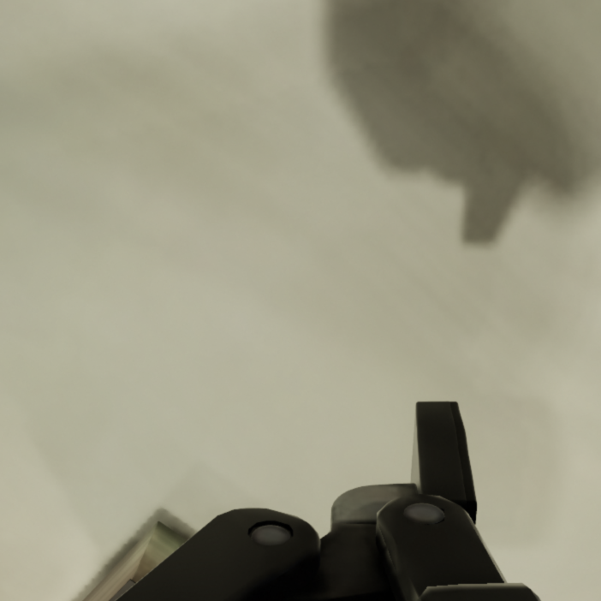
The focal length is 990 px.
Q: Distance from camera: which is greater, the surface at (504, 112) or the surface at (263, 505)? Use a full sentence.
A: Between the surface at (504, 112) and the surface at (263, 505), the one lying at greater depth is the surface at (263, 505).
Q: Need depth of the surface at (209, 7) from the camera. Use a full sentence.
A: The surface at (209, 7) has a depth from the camera of 0.214m.
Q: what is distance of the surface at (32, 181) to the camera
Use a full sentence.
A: From where the picture was taken, the surface at (32, 181) is about 0.242m away.
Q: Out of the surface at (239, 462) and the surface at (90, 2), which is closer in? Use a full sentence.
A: Of the surface at (239, 462) and the surface at (90, 2), the lower depth value goes to the surface at (90, 2).
